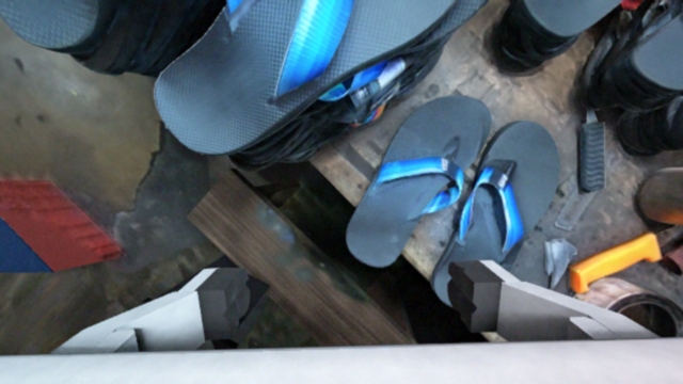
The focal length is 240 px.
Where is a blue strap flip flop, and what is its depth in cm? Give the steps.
Location: (524, 195)
Endpoints: (466, 203), (531, 230)
Size in the image = sqrt((531 - 466)**2 + (230 - 203)**2) = 70 px
Real size ~ 10.2 cm
Distance from the camera = focal length * real size / size in the image = 240 * 10.2 / 70 = 35.0 cm
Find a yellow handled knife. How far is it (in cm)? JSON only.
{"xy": [624, 252], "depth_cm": 32.0}
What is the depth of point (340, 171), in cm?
35.3
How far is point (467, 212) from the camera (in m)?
0.327
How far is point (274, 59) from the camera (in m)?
0.164
